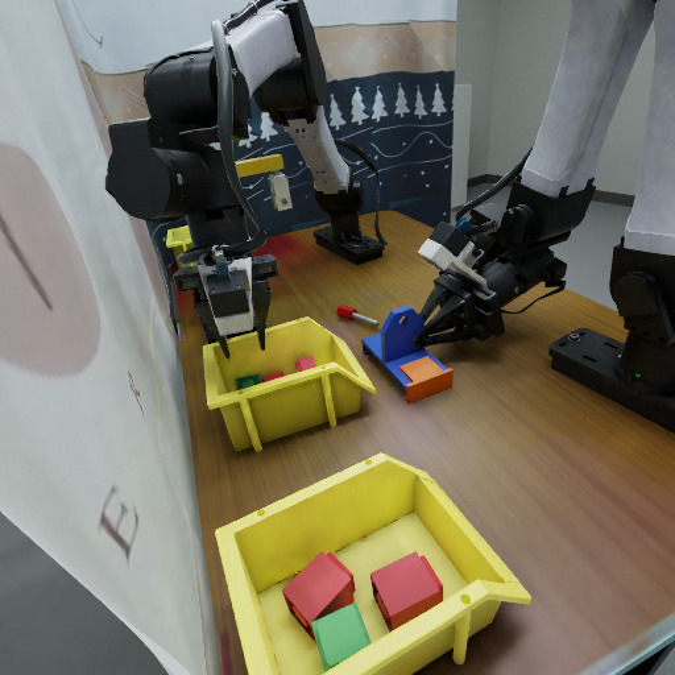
The picture puts the yellow bin located at column 301, row 396 at a depth of 43.6 cm.
The surface at column 248, row 419 has a depth from the camera of 41.8 cm.
In this image, the depth of the yellow stand located at column 272, row 164 is roughly 59.1 cm.
The camera depth at the blue bracket located at column 409, row 361 is 50.8 cm.
The estimated distance from the blue bracket located at column 409, row 361 to the yellow bin located at column 301, row 396 is 15.0 cm.
The camera sees the surface at column 293, row 17 at a depth of 49.6 cm.
